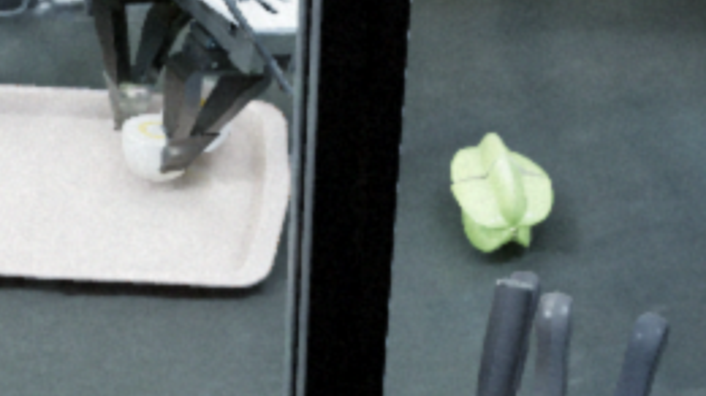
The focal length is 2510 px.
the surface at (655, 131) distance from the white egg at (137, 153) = 0.28 m
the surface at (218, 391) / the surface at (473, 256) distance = 0.16 m
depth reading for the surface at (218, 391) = 1.18 m
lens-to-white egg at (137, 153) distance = 1.28 m
